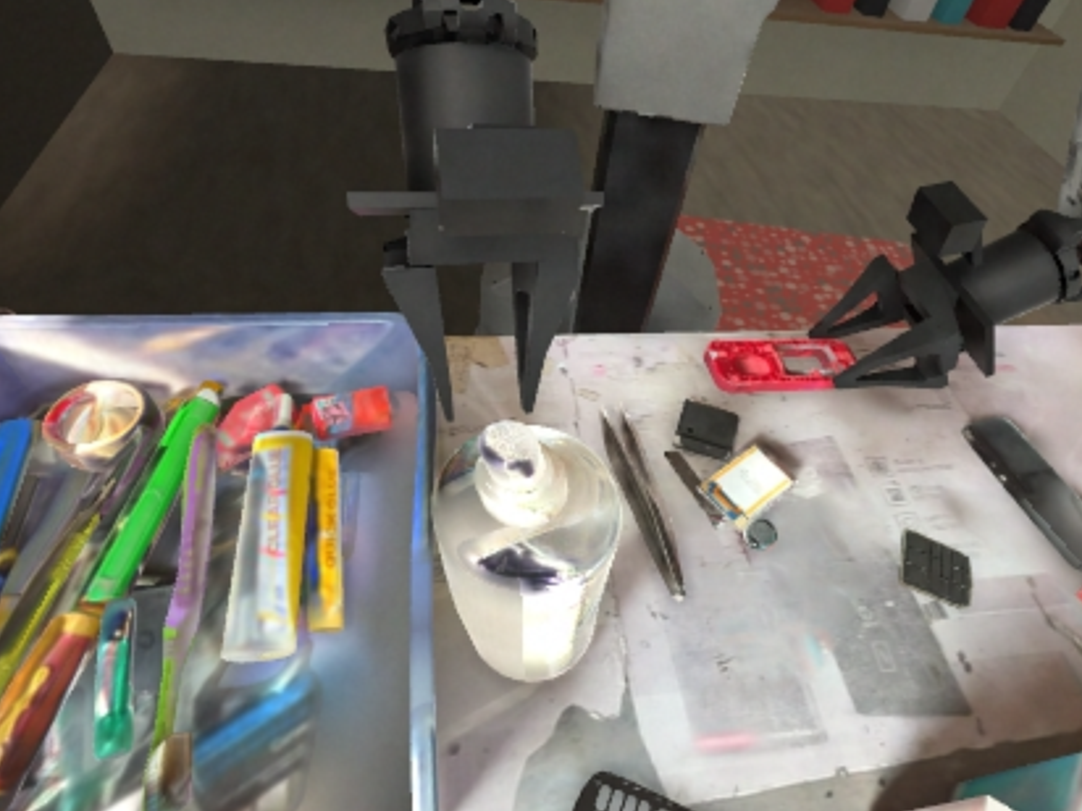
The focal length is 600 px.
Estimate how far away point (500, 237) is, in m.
0.249
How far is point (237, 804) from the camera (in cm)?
25.6
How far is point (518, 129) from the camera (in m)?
0.179
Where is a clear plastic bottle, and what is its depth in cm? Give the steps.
Pixel: (539, 597)
Edge pixels: (446, 574), (619, 531)
Apparent span = √((619 − 446)² + (574 − 531)²) = 178 px
Actual span ≈ 6.6 cm
Depth = focal length × actual span / apparent span = 600 × 6.6 / 178 = 22.2 cm
